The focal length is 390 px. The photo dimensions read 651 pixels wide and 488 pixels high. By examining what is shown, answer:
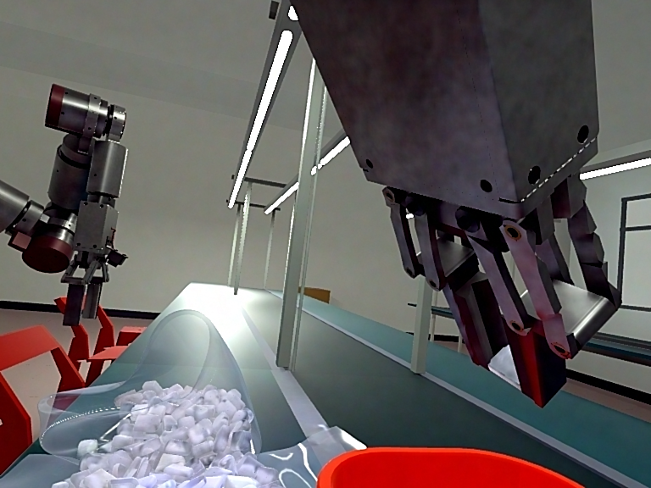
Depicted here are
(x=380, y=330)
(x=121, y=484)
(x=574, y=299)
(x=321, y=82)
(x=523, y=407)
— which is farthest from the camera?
(x=380, y=330)

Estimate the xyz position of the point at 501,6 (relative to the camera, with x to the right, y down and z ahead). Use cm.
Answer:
(4.0, -5.4, 8.8)

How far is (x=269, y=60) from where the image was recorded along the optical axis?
4.382 ft

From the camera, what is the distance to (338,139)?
2028 mm

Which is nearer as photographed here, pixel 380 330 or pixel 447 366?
pixel 447 366

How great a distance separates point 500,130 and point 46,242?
80.7 centimetres

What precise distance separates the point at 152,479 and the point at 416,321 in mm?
959

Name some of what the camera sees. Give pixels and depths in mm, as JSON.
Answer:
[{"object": "red chair", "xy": [31, 347], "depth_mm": 1250}]

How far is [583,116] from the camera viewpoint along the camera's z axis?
115 millimetres

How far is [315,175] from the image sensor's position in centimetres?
113.6

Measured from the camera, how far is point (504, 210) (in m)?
0.117

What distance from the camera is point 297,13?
143 mm

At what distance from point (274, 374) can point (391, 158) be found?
0.962 metres

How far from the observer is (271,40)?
1.214m

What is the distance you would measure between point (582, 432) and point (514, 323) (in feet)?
2.999

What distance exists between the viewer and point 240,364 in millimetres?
1077

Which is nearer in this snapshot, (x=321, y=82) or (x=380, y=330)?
(x=321, y=82)

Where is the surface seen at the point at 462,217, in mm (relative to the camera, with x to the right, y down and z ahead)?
(50, -10, 141)
